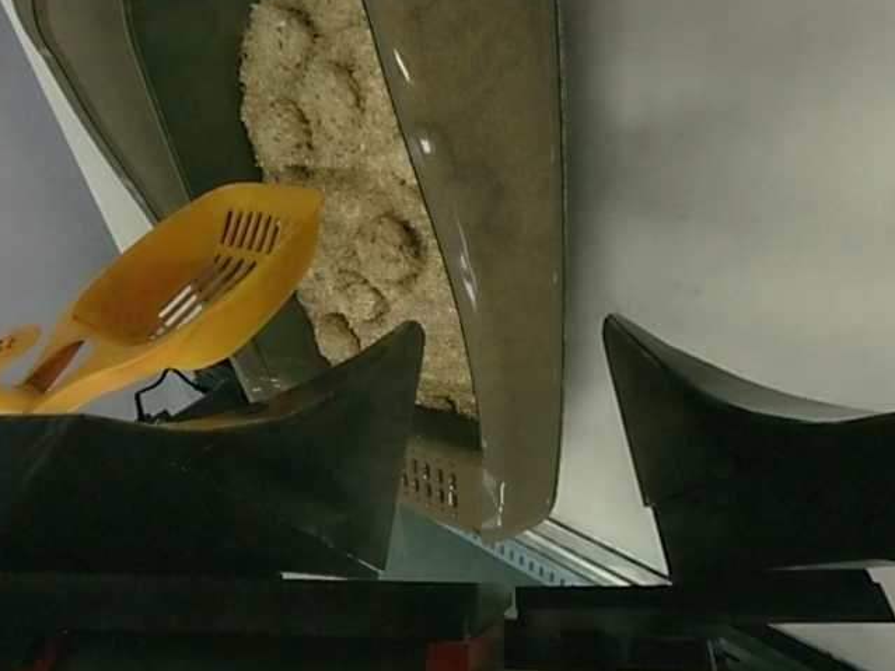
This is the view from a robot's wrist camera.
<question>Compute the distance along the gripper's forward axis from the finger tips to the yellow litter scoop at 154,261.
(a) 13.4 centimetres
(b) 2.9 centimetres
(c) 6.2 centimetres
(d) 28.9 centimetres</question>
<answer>c</answer>
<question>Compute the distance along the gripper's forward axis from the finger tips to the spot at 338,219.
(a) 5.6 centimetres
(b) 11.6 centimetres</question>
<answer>b</answer>
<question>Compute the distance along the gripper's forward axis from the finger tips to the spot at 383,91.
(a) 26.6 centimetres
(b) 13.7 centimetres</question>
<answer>b</answer>
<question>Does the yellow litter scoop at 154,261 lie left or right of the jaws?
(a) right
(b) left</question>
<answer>b</answer>
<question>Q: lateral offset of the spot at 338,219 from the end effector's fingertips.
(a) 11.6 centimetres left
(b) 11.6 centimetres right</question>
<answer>a</answer>
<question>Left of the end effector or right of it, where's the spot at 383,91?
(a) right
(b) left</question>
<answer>b</answer>
